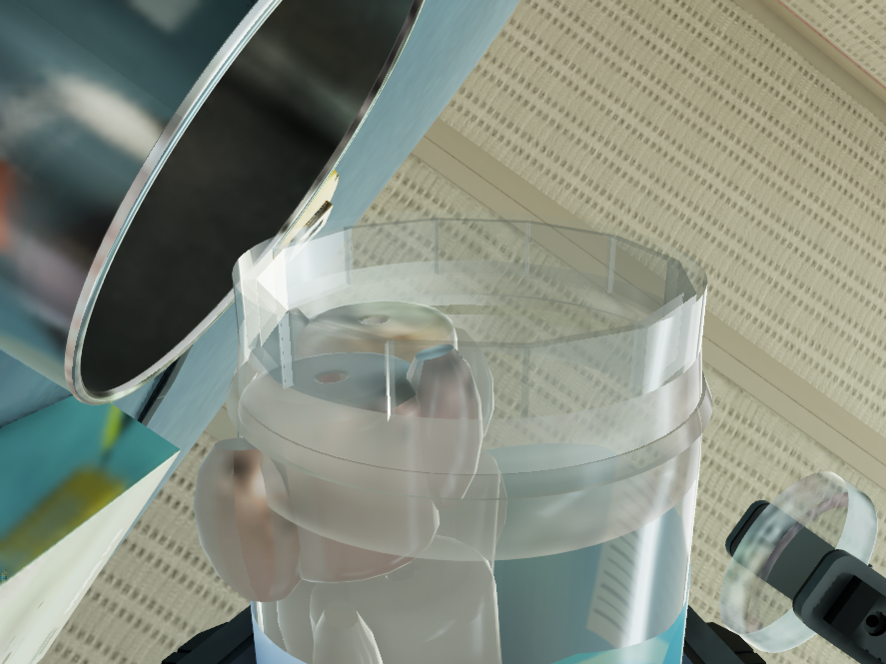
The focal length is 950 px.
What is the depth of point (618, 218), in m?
1.280
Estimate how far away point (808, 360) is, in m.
1.313
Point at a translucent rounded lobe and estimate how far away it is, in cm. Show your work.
Pixel: (233, 529)
Edge pixels: (220, 440), (245, 599)
Size in the image = √((245 - 220)² + (599 - 440)²) = 161 px
Physical size ≈ 1.8 cm
Depth = focal length × physical size / size in the image = 950 × 1.8 / 161 = 10.6 cm
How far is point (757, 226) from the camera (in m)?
1.331
